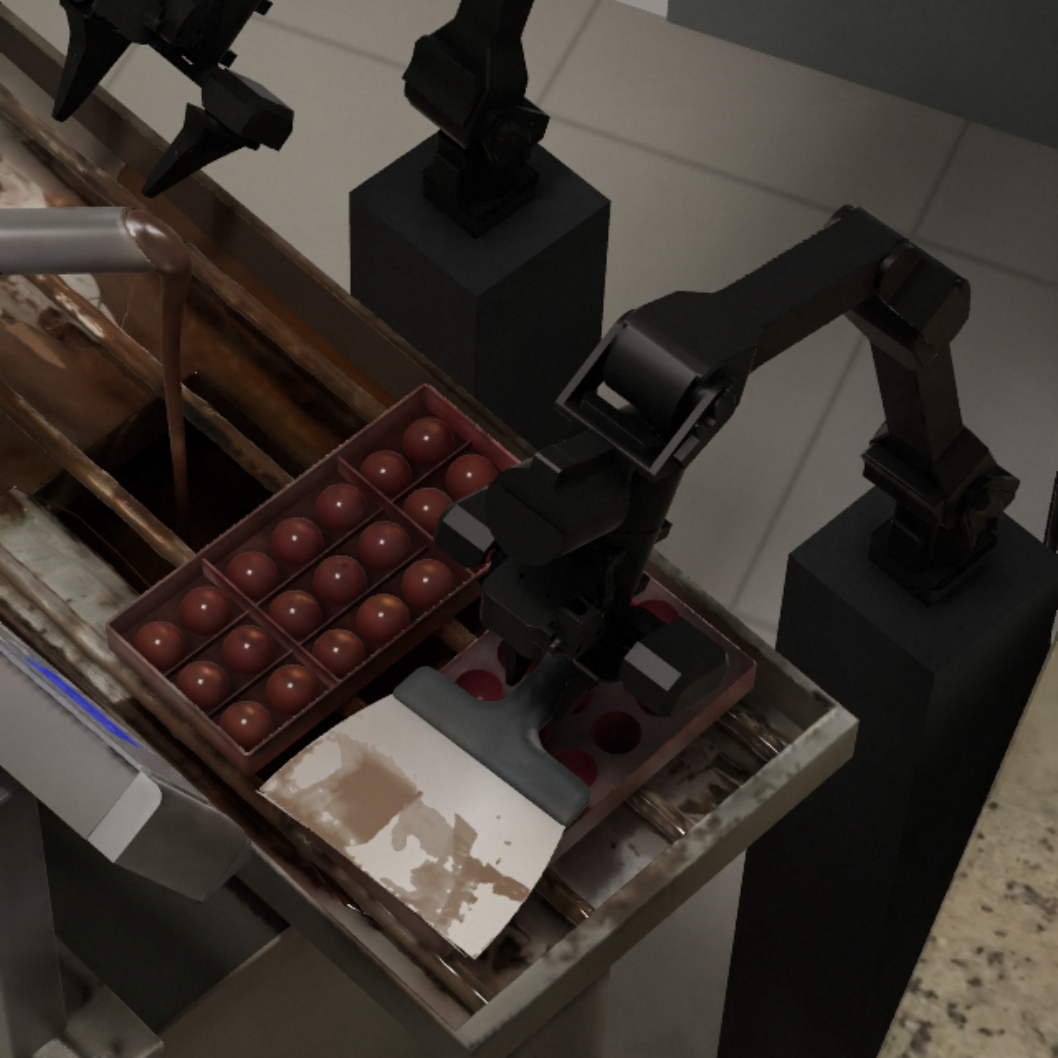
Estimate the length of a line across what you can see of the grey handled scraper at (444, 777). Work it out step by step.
True span ≈ 15.0 cm
Edge pixels: (367, 876), (517, 686)
Span in pixels = sqrt((517 - 367)^2 + (876 - 686)^2) = 242 px
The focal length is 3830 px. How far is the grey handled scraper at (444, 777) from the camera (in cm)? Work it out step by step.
Depth = focal length * true span / span in pixels = 3830 * 15.0 / 242 = 237.4 cm
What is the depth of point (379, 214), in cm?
287.8
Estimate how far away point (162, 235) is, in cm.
225.5
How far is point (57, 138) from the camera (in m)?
2.629
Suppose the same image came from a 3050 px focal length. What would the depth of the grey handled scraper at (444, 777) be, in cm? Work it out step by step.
Depth = focal length * true span / span in pixels = 3050 * 15.0 / 242 = 189.0 cm
